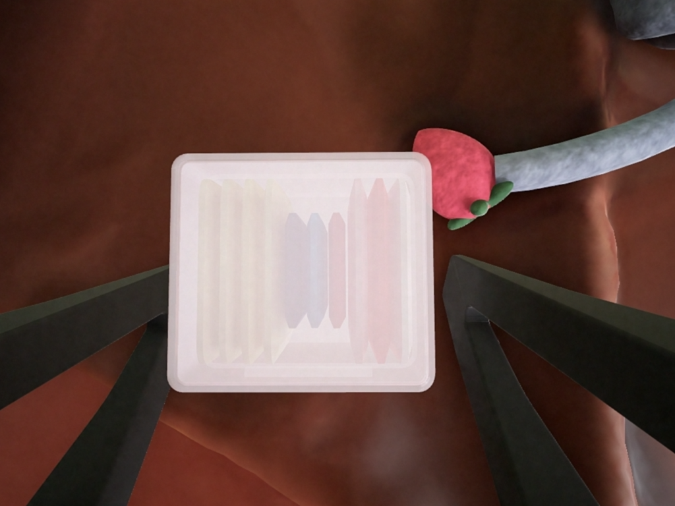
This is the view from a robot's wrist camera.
Query: which one is more distant the translucent plastic box or the grey pincushion at [454, 197]
Result: The grey pincushion
Query: Tell me how wide the translucent plastic box is. Measure in m.
Result: About 0.053 m
